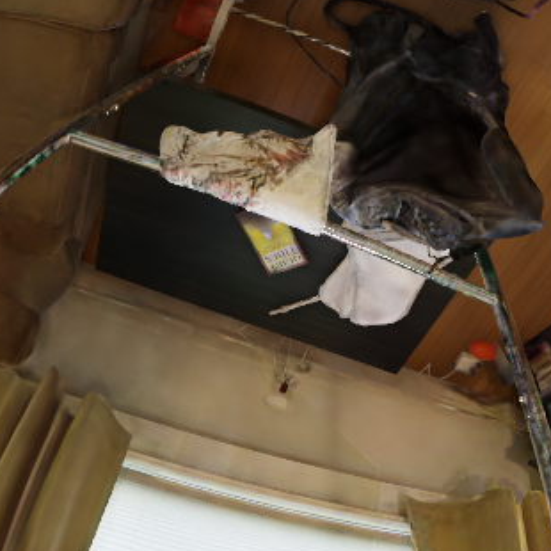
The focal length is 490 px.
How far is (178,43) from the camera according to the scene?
1369 millimetres

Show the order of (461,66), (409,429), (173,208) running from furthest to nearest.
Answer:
(409,429), (461,66), (173,208)

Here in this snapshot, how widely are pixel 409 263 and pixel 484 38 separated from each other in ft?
3.059

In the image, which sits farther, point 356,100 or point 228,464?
point 228,464

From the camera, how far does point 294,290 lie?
4.106 feet

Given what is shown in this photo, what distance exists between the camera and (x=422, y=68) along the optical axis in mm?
1183

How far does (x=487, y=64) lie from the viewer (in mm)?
1240

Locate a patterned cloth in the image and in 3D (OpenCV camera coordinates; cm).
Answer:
[244, 160], at (-5.0, -17.4, 73.8)

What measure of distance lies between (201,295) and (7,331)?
0.527m

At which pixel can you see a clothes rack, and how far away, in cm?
[22, 166], 54.3 cm

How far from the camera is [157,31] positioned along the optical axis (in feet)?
4.337

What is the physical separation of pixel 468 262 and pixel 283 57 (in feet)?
2.592

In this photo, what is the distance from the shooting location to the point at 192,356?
1.694m

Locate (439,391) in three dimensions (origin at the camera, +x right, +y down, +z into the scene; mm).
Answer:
(669, 473, 1887)

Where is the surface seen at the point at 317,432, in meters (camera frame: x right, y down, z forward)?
(0.133, 0.526, 1.586)

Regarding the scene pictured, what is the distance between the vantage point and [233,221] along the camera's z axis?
1.164m

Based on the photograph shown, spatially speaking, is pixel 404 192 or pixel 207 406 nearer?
pixel 404 192

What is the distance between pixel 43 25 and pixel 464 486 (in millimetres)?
1898

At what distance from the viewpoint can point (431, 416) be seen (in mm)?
1807
